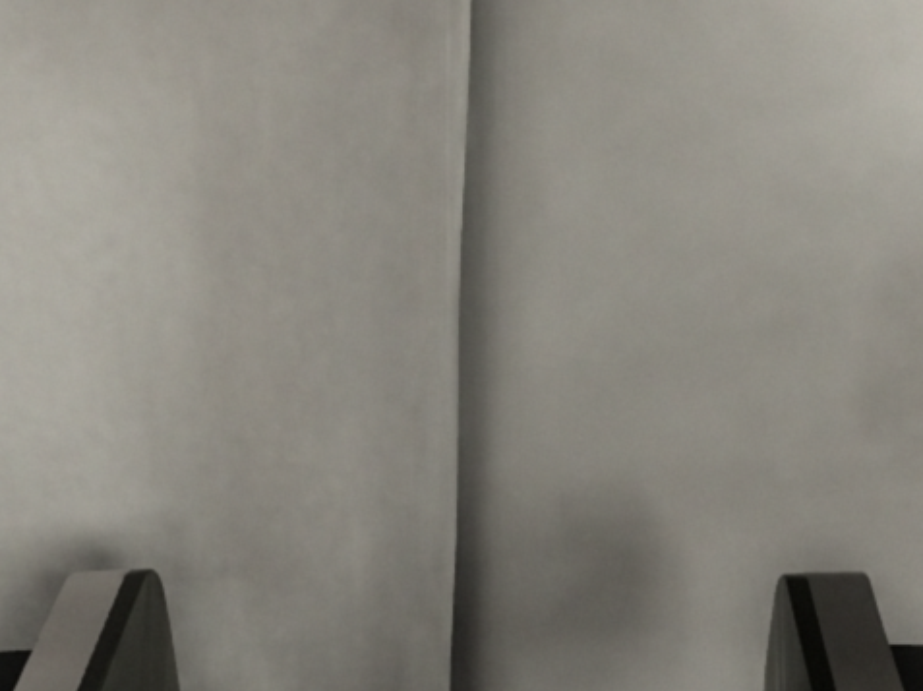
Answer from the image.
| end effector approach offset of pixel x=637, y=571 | 17 mm |
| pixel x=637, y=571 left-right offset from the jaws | 16 mm right |
